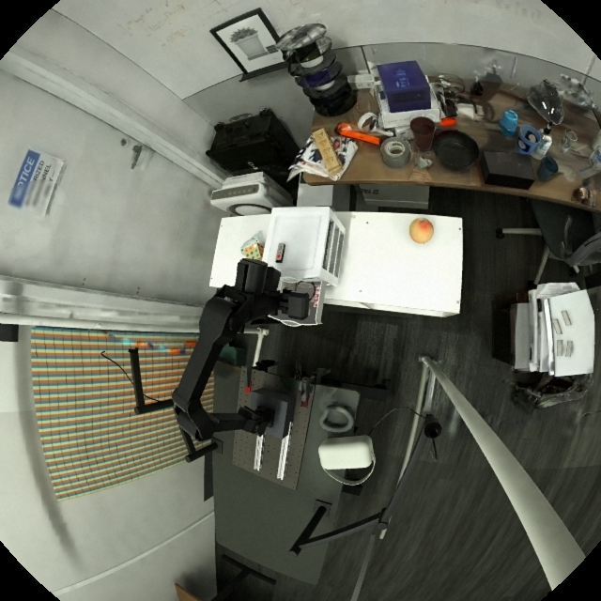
The black box at column 496, row 175 appears at a camera distance of 64 cm.
The black pan at column 461, row 145 appears at a camera distance of 75 cm.
The headset at column 348, row 454 appears at a camera distance of 71 cm.
The purple box at column 401, row 95 appears at a camera distance of 64 cm.
Point column 416, row 381 appears at a camera distance of 144 cm.
Point column 315, row 136 appears at a camera distance of 95 cm.
By my estimate, point column 555, row 416 is 101 cm from the camera.
Along the camera's viewing axis, point column 434, row 162 is 80 cm out.
